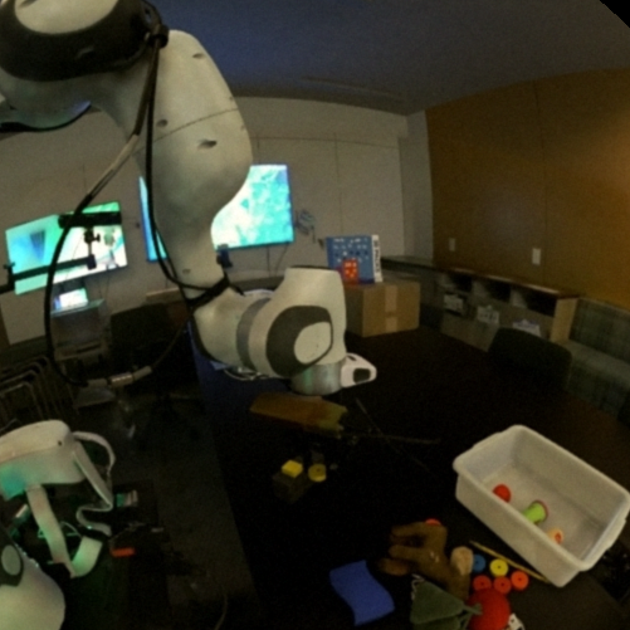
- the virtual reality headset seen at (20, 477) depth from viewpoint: 29.8 cm
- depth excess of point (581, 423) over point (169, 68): 62.6 cm
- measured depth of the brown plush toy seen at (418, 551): 43.7 cm
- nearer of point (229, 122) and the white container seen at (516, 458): point (229, 122)
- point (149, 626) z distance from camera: 25.6 cm
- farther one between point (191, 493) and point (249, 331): point (191, 493)
